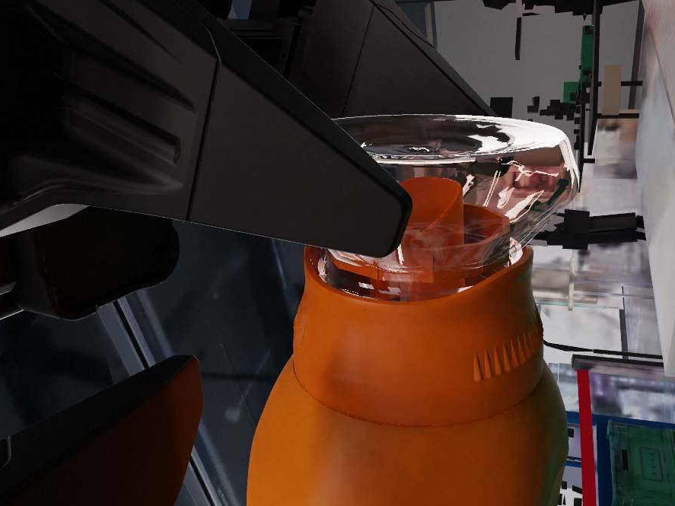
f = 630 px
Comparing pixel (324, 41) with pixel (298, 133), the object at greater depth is pixel (324, 41).
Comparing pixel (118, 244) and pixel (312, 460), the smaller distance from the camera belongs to pixel (312, 460).
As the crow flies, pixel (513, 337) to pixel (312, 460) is 4.6 cm.
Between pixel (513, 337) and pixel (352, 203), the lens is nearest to pixel (352, 203).
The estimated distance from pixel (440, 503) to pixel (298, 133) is 7.2 cm.
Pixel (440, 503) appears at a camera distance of 11.8 cm.
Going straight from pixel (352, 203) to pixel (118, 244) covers 11.1 cm.
